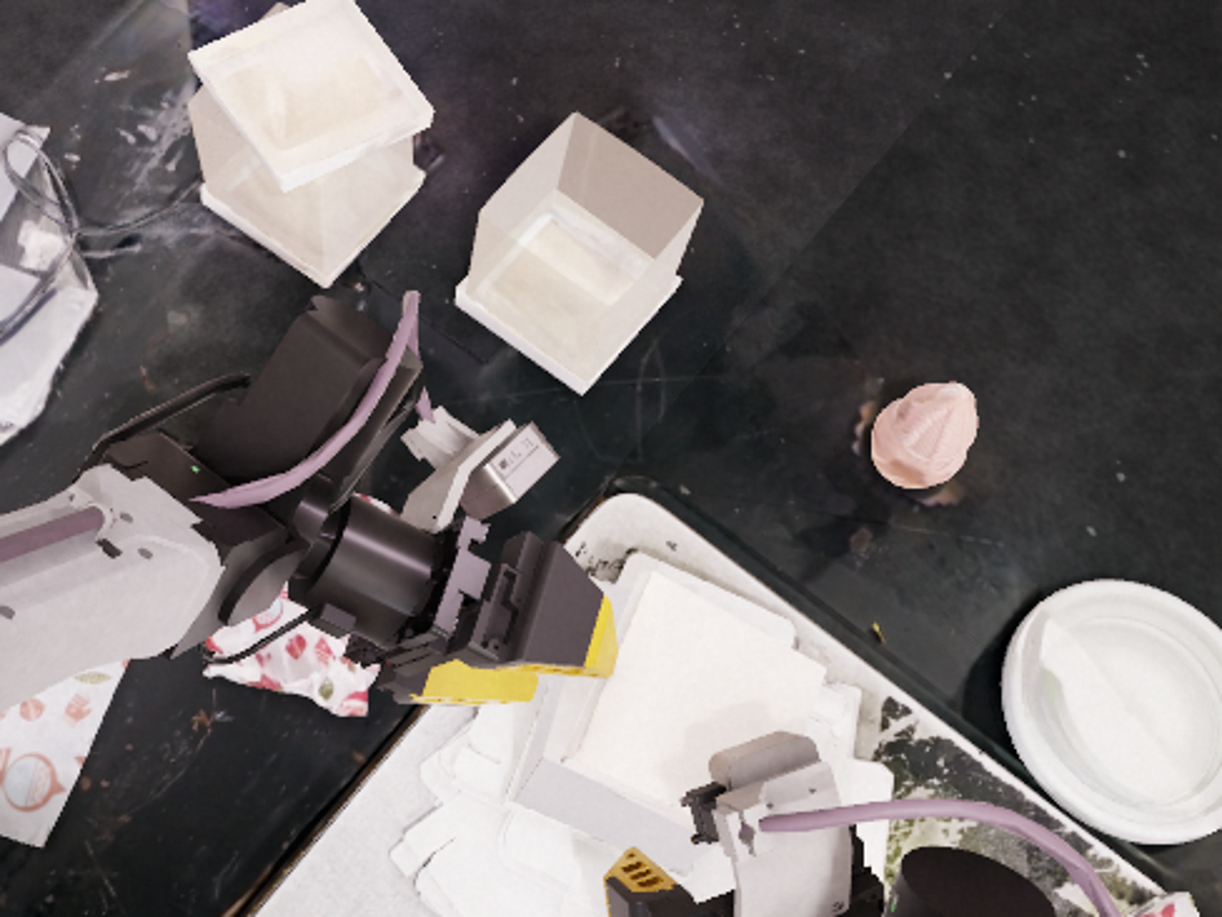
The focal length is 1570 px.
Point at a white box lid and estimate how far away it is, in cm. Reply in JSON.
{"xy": [301, 63], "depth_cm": 91.8}
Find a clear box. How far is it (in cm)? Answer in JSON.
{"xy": [592, 334], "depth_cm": 90.4}
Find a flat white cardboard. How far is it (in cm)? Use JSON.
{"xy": [519, 900], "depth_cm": 81.0}
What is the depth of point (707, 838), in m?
0.659
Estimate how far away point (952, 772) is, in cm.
86.1
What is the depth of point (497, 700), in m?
0.784
